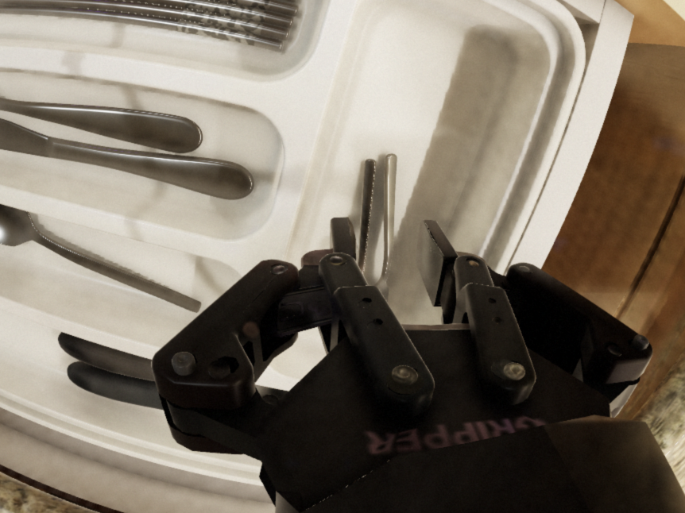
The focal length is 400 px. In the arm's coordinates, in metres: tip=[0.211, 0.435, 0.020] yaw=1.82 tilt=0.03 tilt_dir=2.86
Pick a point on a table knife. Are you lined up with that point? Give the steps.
Table knife: at (234, 175)
Spot straight below the gripper: (375, 219)
Error right in the picture: about -0.068 m
Error up in the picture: about 0.022 m
Picture right, in the arm's axes = (cos(yaw), sin(yaw)) = (cos(1.82), sin(1.82)) = (-0.247, 0.969)
Picture up, in the arm's axes = (-sin(yaw), cos(yaw)) = (-0.969, -0.247)
Move = error right * picture right + error up * picture up = -0.068 * (-0.247, 0.969) + 0.022 * (-0.969, -0.247) = (-0.005, -0.071) m
Target = tip + move = (0.211, 0.435) + (-0.005, -0.071) = (0.206, 0.364) m
Length of the move = sqrt((-0.005)^2 + (-0.071)^2) = 0.071 m
Lined up (within 0.02 m)? 0.071 >= 0.02, so no
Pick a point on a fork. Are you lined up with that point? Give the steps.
Fork: at (141, 133)
Spot straight below the gripper: (375, 219)
Error right in the picture: about -0.111 m
Error up in the picture: about 0.044 m
Picture right, in the arm's axes = (cos(yaw), sin(yaw)) = (cos(1.82), sin(1.82)) = (-0.247, 0.969)
Picture up, in the arm's axes = (-sin(yaw), cos(yaw)) = (-0.969, -0.247)
Move = error right * picture right + error up * picture up = -0.111 * (-0.247, 0.969) + 0.044 * (-0.969, -0.247) = (-0.015, -0.118) m
Target = tip + move = (0.211, 0.435) + (-0.015, -0.118) = (0.196, 0.317) m
Length of the move = sqrt((-0.015)^2 + (-0.118)^2) = 0.119 m
Lined up (within 0.02 m)? 0.119 >= 0.02, so no
